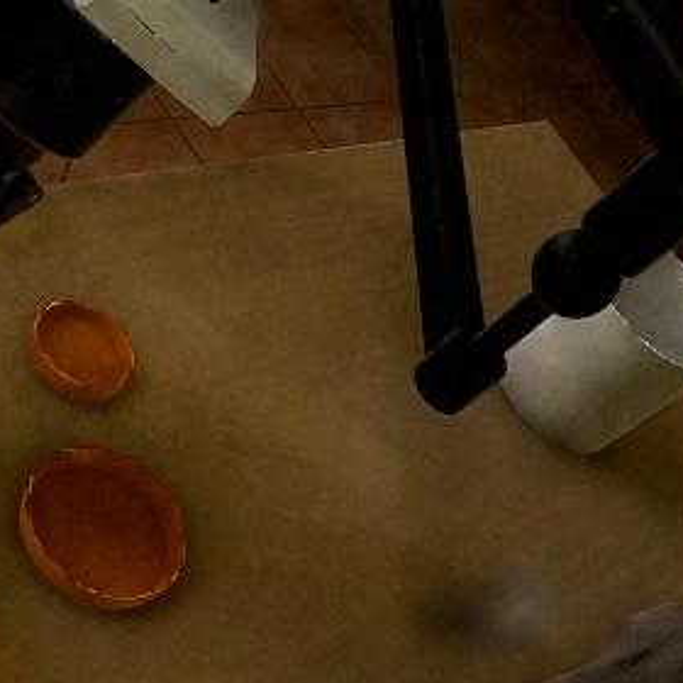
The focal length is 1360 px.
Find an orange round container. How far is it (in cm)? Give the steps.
Pixel: (125, 535)
Endpoints: (39, 464), (164, 589)
Apparent size = √((164 - 39)² + (589 - 464)²) = 177 px
Physical size ≈ 8.8 cm
Depth = focal length · physical size / apparent size = 1360 · 8.8 / 177 = 67.6 cm
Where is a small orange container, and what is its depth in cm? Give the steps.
Pixel: (101, 352)
Endpoints: (41, 311), (119, 388)
Apparent size = √((119 - 41)² + (388 - 311)²) = 110 px
Physical size ≈ 5.9 cm
Depth = focal length · physical size / apparent size = 1360 · 5.9 / 110 = 72.9 cm
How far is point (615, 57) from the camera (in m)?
0.522
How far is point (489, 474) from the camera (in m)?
0.895
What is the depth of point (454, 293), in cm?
62.9
